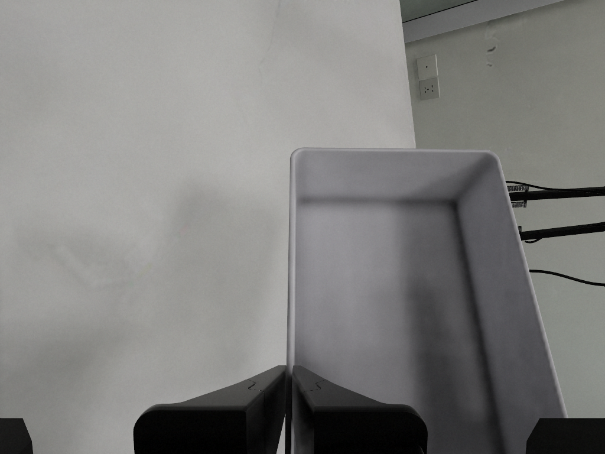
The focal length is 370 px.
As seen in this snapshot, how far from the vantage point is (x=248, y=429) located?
3.83 inches

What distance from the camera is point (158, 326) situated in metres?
0.289

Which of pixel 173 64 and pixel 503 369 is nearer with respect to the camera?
pixel 503 369

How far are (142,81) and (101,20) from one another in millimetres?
42

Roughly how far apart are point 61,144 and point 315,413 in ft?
0.746

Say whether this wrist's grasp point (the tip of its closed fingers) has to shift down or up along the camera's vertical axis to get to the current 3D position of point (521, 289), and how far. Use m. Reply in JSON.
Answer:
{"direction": "up", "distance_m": 0.037}

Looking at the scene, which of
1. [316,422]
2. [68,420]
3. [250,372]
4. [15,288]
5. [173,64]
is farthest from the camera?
[250,372]

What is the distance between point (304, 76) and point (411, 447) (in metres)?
0.394

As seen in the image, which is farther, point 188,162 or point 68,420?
point 188,162

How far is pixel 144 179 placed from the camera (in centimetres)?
27.5

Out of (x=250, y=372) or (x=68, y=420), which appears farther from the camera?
(x=250, y=372)

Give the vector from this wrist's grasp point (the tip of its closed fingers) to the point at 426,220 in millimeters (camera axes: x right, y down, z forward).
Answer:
(82, -69, 64)

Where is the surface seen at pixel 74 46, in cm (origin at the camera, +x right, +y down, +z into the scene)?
(-14.3, -11.3, 23.5)

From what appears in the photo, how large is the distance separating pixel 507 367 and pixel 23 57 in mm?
307

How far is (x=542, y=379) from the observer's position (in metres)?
0.153

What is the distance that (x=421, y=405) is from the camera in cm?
18.8

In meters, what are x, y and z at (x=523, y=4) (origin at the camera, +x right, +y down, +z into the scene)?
(0.749, -0.753, 1.268)

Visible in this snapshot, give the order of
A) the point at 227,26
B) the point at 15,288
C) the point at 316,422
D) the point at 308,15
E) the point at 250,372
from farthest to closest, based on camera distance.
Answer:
the point at 308,15
the point at 250,372
the point at 227,26
the point at 15,288
the point at 316,422

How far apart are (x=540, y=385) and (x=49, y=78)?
0.991 ft

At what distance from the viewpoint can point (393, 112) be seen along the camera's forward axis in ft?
1.967

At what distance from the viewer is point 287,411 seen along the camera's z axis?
0.459 ft

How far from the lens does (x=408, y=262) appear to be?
219 mm

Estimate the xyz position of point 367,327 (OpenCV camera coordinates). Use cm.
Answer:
(3.5, 5.4, 20.3)

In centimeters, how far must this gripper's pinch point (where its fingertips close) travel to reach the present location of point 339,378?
3.7

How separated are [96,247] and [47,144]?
0.229 ft

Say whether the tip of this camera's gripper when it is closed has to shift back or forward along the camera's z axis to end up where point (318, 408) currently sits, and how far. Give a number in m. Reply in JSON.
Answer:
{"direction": "back", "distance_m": 0.072}

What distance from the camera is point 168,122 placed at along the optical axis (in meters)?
0.288
